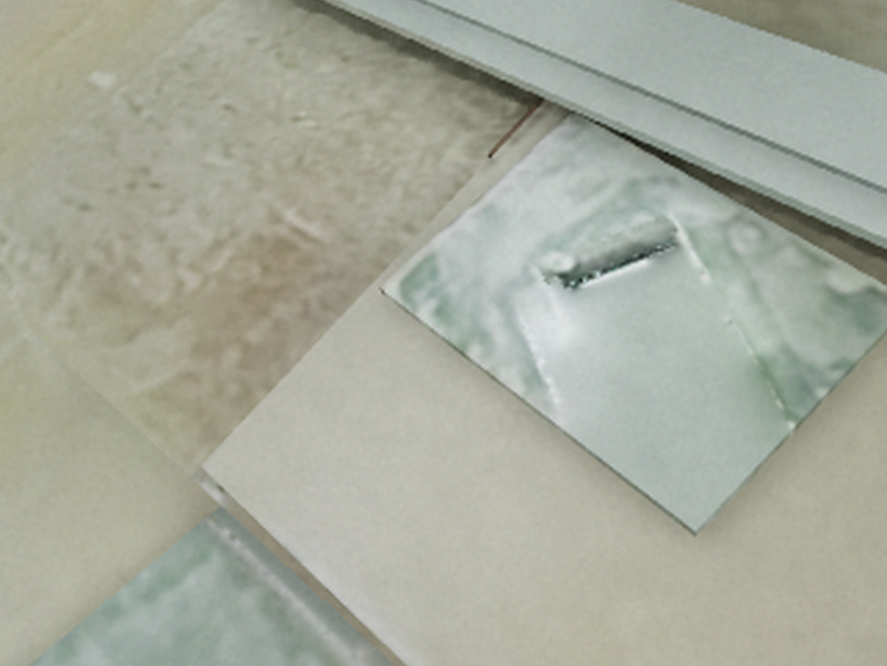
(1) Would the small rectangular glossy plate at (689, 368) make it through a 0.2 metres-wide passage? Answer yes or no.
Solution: Yes.
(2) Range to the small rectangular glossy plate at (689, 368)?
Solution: 0.224 metres.
